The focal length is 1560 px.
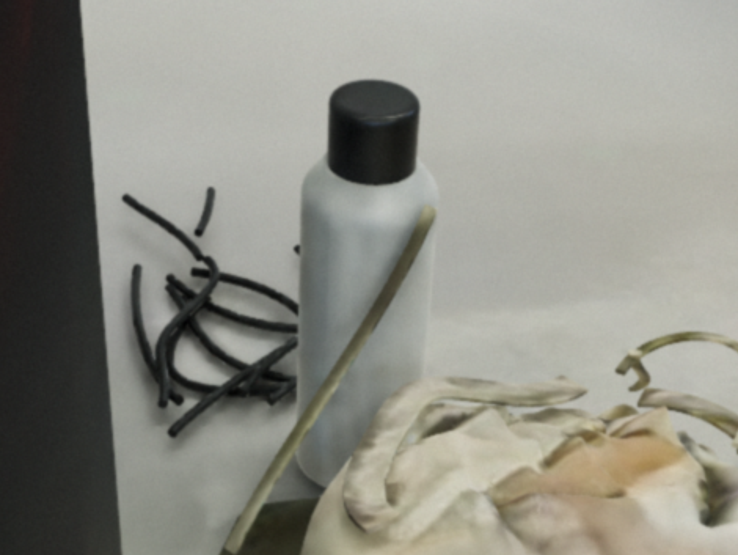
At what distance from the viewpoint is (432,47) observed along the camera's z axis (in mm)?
1488

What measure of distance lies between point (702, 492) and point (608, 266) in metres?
0.390

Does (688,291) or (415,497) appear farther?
(688,291)

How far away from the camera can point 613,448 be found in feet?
2.730

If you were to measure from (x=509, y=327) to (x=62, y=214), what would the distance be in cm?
59.2

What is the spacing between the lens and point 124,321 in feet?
3.602

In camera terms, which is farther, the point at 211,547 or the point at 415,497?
the point at 211,547

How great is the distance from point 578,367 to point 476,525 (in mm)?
372

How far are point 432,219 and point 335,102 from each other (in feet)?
0.267

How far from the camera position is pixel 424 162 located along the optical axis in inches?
51.36

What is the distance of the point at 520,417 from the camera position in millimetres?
875

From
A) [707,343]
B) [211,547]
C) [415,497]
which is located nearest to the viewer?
[415,497]

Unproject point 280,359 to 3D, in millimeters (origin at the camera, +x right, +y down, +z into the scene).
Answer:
(-59, 54, 1037)

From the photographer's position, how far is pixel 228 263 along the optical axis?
3.822ft

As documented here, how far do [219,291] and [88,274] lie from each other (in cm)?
53.7

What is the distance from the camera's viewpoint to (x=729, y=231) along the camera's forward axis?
1.236 meters

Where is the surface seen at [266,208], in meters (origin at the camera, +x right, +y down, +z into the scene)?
(-0.080, -0.054, 1.232)

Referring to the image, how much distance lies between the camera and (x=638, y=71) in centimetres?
146.9

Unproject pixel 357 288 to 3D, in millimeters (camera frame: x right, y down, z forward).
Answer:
(-6, 6, 868)

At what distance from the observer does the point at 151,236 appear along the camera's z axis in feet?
3.906

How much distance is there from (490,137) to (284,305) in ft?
1.066

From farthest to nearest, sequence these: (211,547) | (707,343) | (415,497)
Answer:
(707,343)
(211,547)
(415,497)
